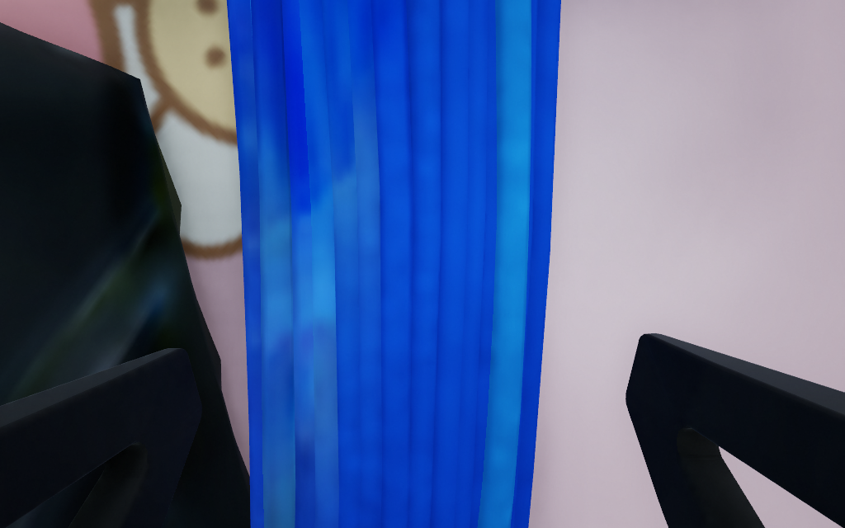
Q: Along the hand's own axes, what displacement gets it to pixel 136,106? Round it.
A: 5 cm left, 4 cm up, 3 cm forward.
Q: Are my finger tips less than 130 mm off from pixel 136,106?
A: Yes.
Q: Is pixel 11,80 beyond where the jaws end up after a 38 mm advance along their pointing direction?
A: No.
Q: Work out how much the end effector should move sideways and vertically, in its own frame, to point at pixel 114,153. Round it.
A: 5 cm left, 3 cm up.
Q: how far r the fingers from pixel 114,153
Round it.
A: 6 cm.
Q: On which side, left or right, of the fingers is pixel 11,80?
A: Left.
